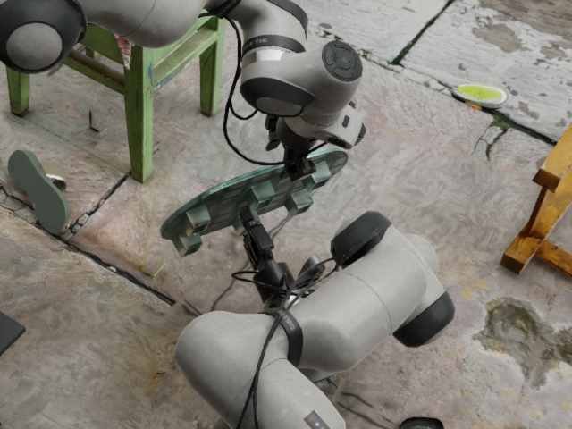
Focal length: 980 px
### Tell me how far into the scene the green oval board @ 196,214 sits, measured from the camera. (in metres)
1.79

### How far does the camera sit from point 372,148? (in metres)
2.53

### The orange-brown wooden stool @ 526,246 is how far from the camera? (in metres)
2.28

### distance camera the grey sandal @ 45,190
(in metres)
2.23

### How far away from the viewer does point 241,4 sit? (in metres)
1.46

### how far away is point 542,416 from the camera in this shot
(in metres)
2.06

